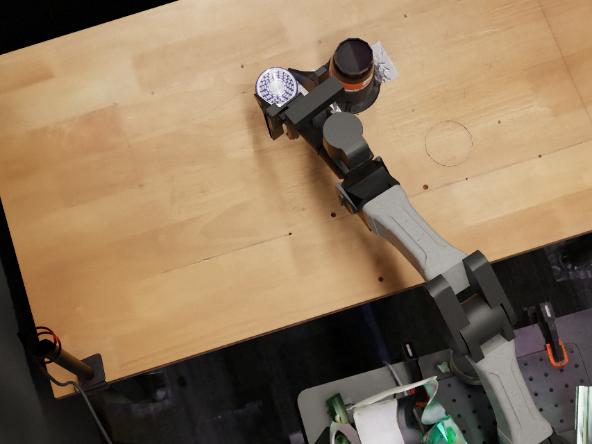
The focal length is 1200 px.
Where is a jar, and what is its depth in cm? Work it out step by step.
Position in the image: (350, 66)
Edges: (351, 38), (351, 91)
Size in pixels = 91 − 38 = 53 px
Actual size ≈ 9.0 cm
Depth = focal length × actual size / size in pixels = 1200 × 9.0 / 53 = 203.8 cm
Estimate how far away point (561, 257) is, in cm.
280.9
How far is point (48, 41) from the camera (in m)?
2.061
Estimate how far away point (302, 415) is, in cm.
191.7
